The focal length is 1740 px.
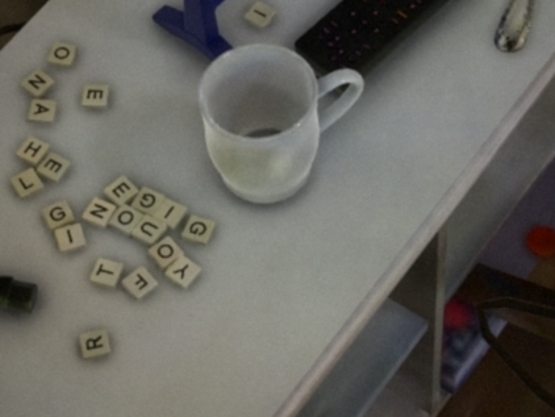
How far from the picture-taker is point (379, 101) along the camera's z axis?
1.298 meters

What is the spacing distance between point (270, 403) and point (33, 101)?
0.307 metres

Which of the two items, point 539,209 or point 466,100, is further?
point 539,209

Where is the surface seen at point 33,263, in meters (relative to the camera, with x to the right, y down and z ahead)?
(-0.174, 0.039, 1.244)

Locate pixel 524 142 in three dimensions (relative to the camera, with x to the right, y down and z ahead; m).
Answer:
(0.228, -0.061, 1.611)

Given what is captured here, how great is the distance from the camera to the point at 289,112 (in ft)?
4.143

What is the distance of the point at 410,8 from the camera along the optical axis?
1308 mm

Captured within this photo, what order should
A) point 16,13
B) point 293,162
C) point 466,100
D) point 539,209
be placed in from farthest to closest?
1. point 539,209
2. point 16,13
3. point 466,100
4. point 293,162

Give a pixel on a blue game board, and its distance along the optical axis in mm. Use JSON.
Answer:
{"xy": [195, 17], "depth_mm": 1289}

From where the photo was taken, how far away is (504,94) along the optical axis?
129.5cm

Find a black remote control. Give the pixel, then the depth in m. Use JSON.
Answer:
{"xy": [376, 19], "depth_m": 1.305}

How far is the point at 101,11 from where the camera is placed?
4.454ft

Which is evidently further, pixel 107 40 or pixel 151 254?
pixel 107 40

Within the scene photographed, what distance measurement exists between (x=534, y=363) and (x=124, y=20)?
2.347ft

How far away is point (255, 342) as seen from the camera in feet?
3.942

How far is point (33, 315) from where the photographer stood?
4.012 ft

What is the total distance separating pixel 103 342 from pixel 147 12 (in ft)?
0.947

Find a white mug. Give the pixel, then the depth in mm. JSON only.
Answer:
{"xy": [278, 150], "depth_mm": 1184}

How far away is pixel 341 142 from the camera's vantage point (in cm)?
128.2

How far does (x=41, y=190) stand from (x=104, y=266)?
0.085 metres
